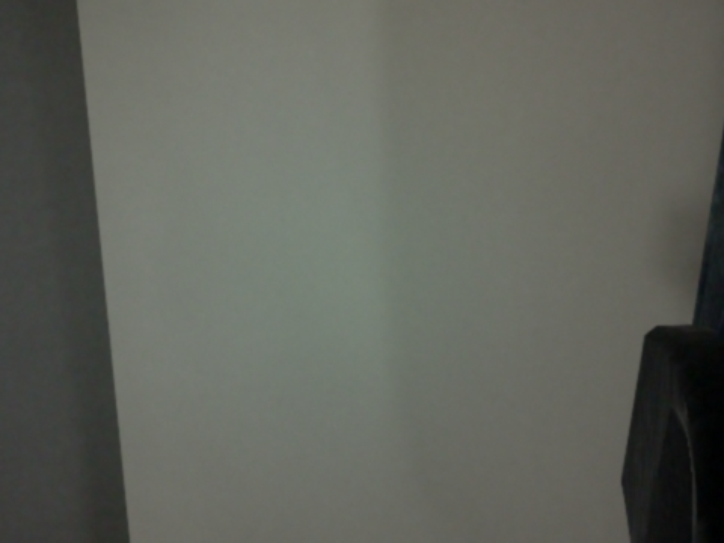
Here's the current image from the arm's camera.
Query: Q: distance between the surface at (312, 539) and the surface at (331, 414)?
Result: approximately 1.9 inches
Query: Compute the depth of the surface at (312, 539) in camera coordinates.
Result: approximately 15.6 inches
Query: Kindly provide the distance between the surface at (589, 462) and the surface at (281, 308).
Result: approximately 4.3 inches
